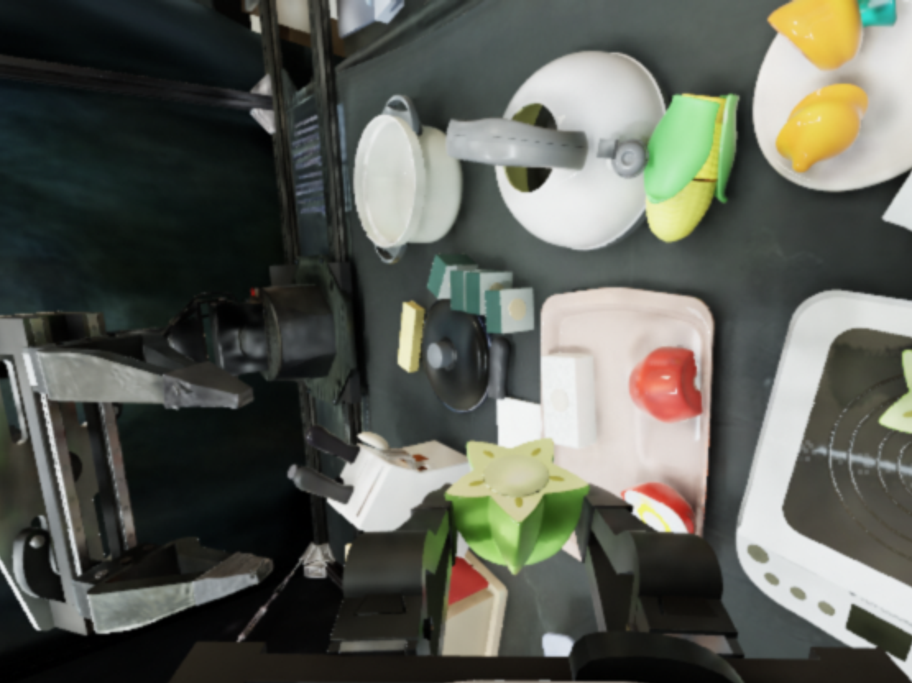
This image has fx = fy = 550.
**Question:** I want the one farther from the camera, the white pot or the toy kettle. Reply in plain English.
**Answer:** Looking at the white pot and the toy kettle, the one further back is the white pot.

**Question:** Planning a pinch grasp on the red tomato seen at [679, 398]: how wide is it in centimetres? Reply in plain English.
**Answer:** The width of the red tomato seen at [679, 398] is 4.6 cm.

